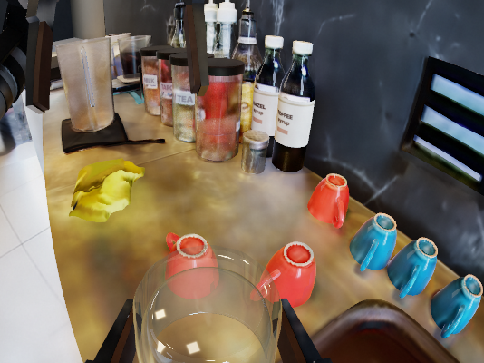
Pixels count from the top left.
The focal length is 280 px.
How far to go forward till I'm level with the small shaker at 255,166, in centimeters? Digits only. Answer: 37.0
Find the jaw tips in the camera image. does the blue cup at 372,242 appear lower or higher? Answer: higher
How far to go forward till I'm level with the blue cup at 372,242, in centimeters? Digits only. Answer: 17.1
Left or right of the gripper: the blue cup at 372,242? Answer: right
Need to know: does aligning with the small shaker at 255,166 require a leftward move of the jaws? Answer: nope
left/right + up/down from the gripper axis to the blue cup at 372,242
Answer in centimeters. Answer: 20.9 to the right and 4.5 down
